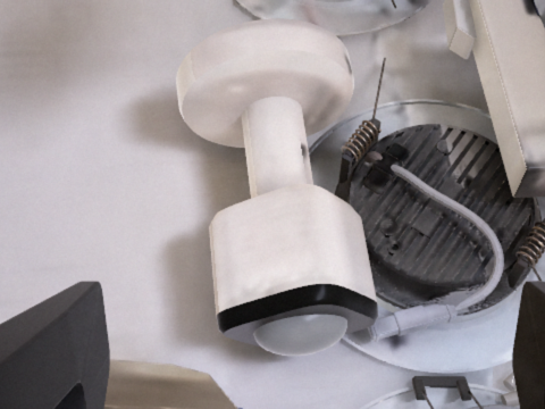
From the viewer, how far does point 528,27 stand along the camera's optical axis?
31.9cm

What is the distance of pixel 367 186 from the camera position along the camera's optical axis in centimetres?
32.3

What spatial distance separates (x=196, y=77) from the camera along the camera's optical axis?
0.309 metres

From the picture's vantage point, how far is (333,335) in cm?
28.5

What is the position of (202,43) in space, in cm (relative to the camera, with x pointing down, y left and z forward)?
(-5.7, 2.5, 31.0)

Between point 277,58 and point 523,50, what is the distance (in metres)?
0.091

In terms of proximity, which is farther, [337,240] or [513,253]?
[513,253]

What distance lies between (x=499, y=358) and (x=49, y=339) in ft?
0.814

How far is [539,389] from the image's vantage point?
0.109 meters

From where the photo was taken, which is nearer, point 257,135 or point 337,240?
point 337,240

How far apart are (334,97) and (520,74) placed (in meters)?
0.068

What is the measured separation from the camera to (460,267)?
0.308m

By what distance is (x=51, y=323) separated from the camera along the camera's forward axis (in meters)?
0.094

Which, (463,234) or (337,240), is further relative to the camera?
(463,234)

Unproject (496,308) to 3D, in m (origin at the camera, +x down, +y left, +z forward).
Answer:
(0.038, -0.083, 0.319)

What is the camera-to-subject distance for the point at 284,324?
278mm

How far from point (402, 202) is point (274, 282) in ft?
0.231
